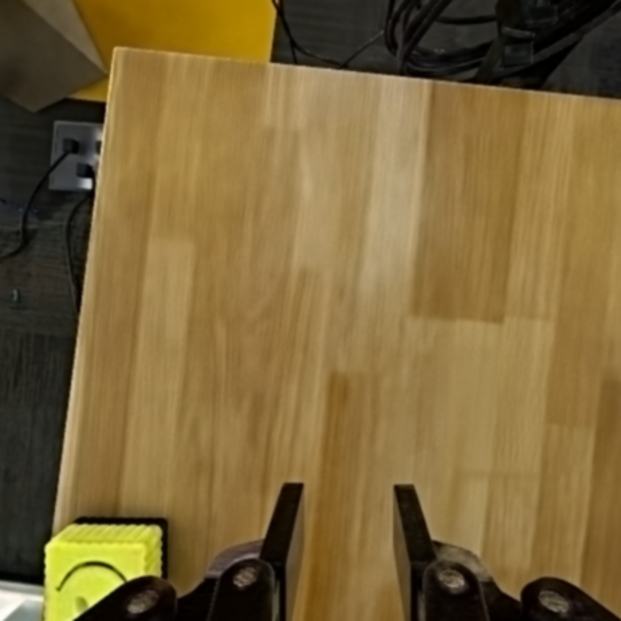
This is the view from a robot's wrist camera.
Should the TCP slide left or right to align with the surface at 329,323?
The answer is left.
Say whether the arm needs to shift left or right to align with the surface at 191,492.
The answer is left.
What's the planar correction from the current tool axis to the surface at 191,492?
It's 0.087 metres to the left and 0.036 metres down.
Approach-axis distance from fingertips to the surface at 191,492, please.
0.080 metres more.
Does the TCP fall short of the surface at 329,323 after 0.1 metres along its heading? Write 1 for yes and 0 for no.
0
